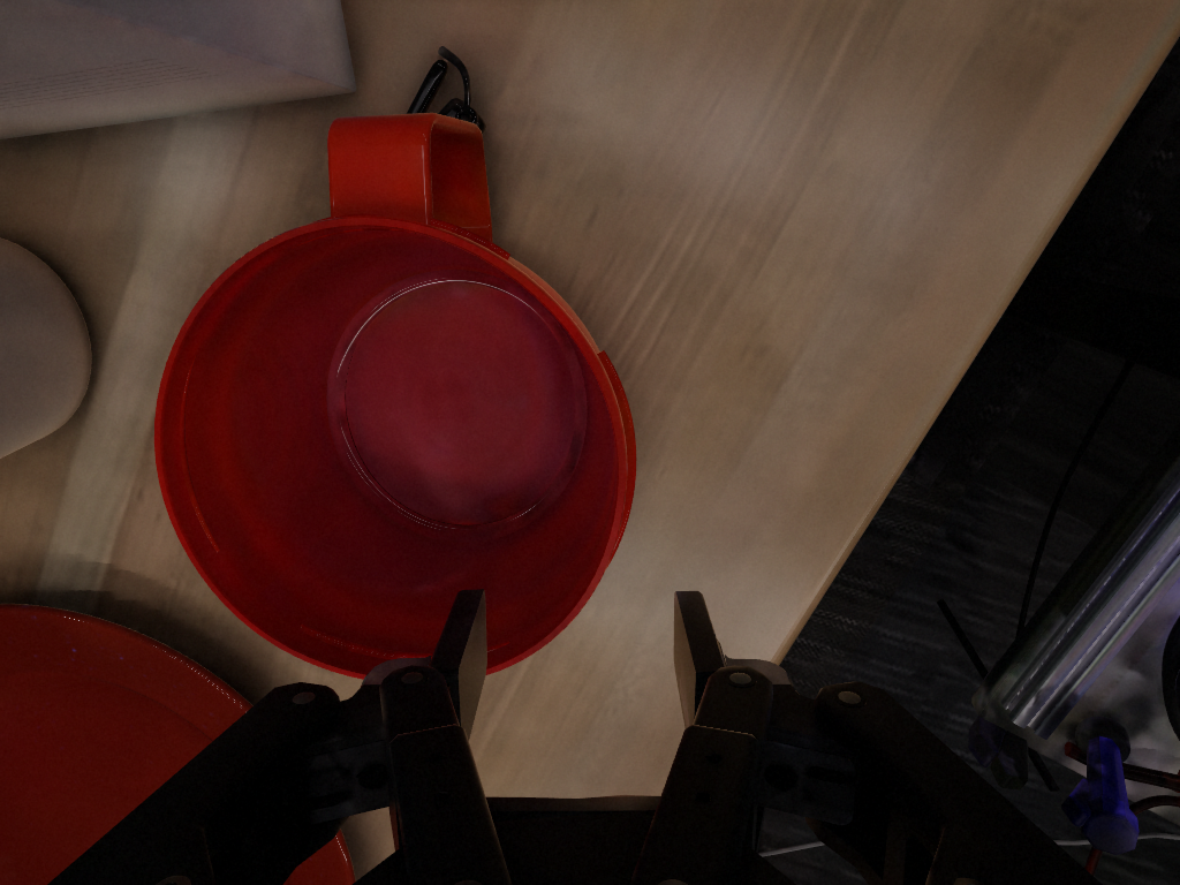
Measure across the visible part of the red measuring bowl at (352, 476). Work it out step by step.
Actual size ≈ 14.1 cm
Edges: (274, 237), (515, 663)
Size in pixels = sqrt((515 - 274)^2 + (663 - 237)^2) = 489 px
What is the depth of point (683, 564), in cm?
32.5
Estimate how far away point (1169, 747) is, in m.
0.552
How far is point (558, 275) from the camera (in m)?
0.302
